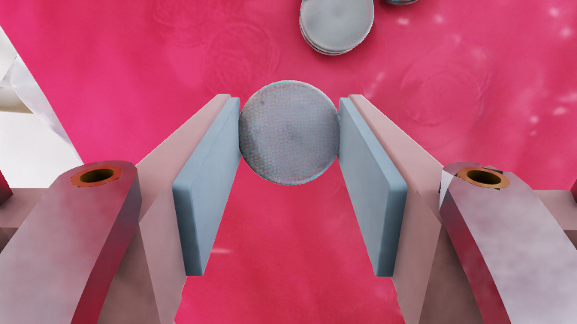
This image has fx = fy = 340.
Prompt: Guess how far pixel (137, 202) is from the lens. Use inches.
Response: 1.7 inches

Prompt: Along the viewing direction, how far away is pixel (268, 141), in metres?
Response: 0.105 metres

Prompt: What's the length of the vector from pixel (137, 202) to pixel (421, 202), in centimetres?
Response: 3.9 centimetres

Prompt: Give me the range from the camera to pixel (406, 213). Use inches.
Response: 2.1 inches

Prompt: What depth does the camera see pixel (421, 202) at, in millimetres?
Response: 48 millimetres

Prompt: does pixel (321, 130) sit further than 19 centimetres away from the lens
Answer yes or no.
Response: No

